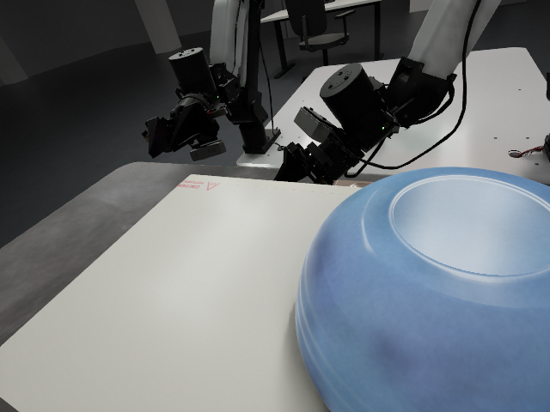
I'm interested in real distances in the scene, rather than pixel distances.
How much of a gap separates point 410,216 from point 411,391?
5.5cm

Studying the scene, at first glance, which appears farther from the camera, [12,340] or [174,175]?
[174,175]

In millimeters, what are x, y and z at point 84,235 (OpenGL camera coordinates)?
(-398, -62, -621)

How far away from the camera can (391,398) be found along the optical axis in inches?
3.36

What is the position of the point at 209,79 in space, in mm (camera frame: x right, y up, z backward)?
(-117, 226, -530)

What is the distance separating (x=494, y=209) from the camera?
0.102m

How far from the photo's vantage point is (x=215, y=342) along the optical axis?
146 millimetres

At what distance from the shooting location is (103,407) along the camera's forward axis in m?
0.132

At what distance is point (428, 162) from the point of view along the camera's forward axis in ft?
1.889

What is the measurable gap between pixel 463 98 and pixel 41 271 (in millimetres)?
735

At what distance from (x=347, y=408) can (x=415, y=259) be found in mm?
56

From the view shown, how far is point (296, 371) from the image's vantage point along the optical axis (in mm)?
128

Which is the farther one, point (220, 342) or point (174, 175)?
point (174, 175)

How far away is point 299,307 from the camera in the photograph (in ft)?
0.422

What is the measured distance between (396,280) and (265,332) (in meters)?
0.080

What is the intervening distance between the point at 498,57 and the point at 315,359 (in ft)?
3.721

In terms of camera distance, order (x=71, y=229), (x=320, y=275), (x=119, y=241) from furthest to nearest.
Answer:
(x=71, y=229), (x=119, y=241), (x=320, y=275)

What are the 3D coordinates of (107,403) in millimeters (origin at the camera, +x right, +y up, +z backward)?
(-75, -89, -133)

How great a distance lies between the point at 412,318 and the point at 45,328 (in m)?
0.200

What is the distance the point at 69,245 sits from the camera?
605 millimetres

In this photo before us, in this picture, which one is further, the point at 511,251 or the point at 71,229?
the point at 71,229

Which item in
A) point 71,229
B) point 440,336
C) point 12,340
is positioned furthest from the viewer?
point 71,229

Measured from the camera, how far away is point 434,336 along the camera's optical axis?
8.0 cm
